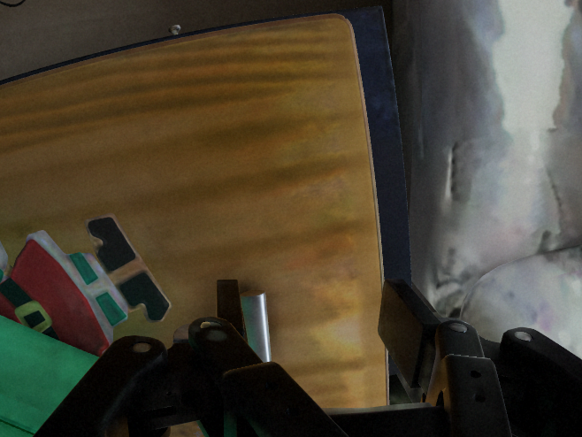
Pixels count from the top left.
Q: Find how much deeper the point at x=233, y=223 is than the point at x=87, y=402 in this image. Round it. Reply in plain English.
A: 10 centimetres behind.
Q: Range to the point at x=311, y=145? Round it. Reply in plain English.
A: About 18 centimetres.
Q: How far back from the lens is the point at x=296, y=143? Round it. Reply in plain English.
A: The point at x=296, y=143 sits about 18 centimetres away.
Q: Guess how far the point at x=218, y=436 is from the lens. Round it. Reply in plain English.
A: Approximately 11 centimetres.
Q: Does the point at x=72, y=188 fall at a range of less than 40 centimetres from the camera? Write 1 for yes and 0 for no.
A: 1
